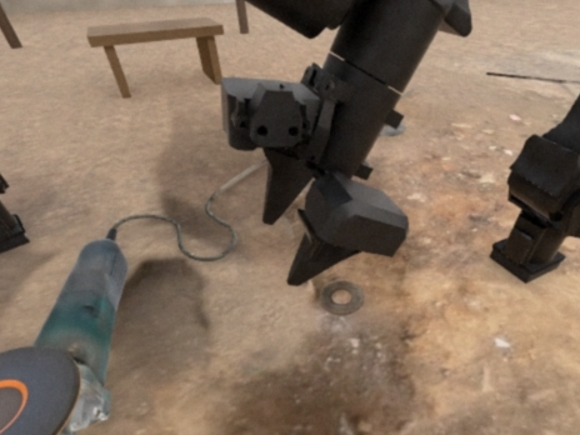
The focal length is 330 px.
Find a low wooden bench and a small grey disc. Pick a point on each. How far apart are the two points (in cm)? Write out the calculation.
Low wooden bench: pixel (124, 34), depth ≈ 95.3 cm
Small grey disc: pixel (328, 289), depth ≈ 43.1 cm
Gap in the image plane ≈ 89.3 cm
Depth gap = 95.3 - 43.1 = 52.2 cm
Straight-line distance = √(gap in the image plane² + depth gap²) = √(89.3² + 52.2²) = 103.4 cm
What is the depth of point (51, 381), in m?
0.24
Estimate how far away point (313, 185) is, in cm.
20.5
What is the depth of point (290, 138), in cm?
19.6
